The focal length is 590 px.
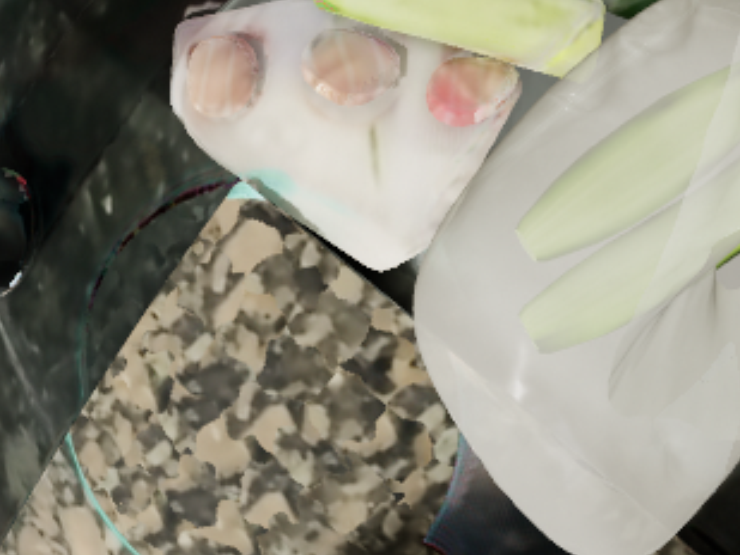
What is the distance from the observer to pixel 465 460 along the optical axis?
8.63 inches

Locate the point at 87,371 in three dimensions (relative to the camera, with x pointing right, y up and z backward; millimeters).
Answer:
(-141, -49, -270)

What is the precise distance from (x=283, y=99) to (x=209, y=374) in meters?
0.121

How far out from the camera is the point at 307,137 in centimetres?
23.9

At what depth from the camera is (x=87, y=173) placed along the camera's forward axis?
27.4 cm

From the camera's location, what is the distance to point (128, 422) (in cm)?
24.2

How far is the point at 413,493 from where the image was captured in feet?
0.727

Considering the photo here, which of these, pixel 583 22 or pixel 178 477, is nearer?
pixel 583 22

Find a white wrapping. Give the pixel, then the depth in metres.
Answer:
(278, 147), 0.240 metres

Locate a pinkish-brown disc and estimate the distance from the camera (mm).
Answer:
[338, 53], 237 mm

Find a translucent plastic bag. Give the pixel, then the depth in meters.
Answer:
(580, 403), 0.152 meters

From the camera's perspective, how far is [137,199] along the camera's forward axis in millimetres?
269

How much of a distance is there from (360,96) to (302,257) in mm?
70

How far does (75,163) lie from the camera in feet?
0.904

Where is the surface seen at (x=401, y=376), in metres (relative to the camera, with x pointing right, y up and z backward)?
(0.012, -0.038, -0.224)

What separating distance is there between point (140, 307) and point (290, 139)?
0.109 meters

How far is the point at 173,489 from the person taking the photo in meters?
0.237

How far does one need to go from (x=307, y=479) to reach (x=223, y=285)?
8.6 centimetres
